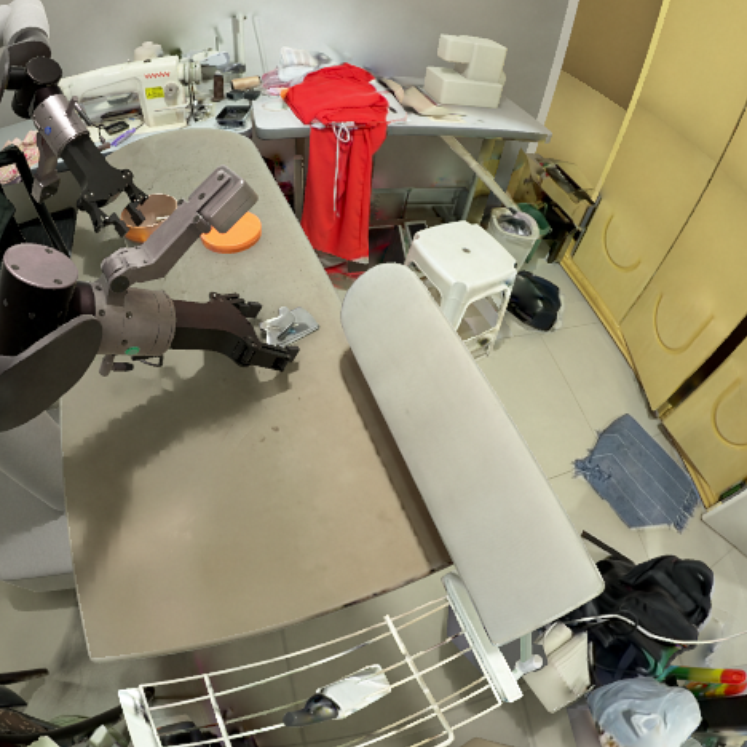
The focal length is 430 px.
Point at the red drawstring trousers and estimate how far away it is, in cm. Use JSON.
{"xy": [343, 163], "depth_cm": 129.2}
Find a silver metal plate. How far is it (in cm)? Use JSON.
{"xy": [296, 323], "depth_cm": 50.1}
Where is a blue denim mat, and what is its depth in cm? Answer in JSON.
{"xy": [636, 476], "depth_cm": 123.5}
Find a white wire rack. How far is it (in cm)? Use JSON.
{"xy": [144, 733], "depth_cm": 22.5}
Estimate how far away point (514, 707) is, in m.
0.78
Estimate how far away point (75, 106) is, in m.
0.44
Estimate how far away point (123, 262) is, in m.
0.29
